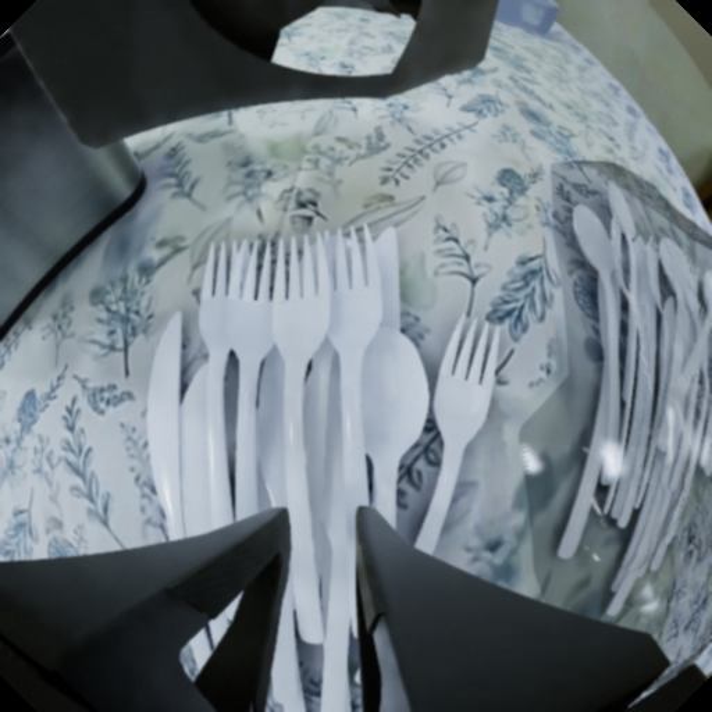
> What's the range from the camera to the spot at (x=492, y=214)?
155 mm
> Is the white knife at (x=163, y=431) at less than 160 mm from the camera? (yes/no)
Yes
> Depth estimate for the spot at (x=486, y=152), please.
171 mm
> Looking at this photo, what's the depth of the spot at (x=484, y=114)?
186 mm
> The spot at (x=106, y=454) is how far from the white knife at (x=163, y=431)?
37 mm
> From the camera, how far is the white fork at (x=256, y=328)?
126 mm
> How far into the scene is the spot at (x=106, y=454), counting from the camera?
113 mm
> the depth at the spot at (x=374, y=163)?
161 mm
